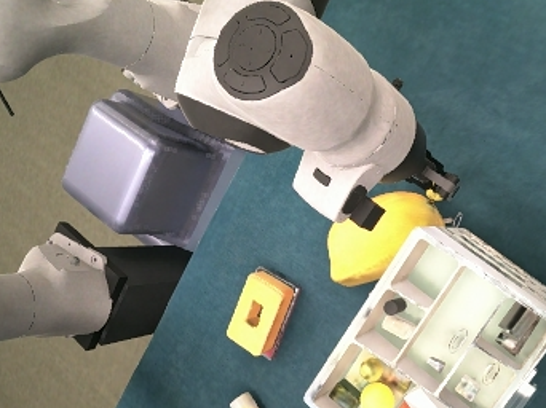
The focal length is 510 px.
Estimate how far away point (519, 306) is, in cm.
47.5
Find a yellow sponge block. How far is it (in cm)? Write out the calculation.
Pixel: (245, 316)
Opposite edges: (245, 349), (274, 277)
Size in the image = √((274 - 245)² + (349 - 277)²) = 78 px
Real size ≈ 11.9 cm
Depth = focal length × real size / size in the image = 510 × 11.9 / 78 = 77.8 cm
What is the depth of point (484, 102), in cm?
68.3
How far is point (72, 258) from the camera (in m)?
0.950
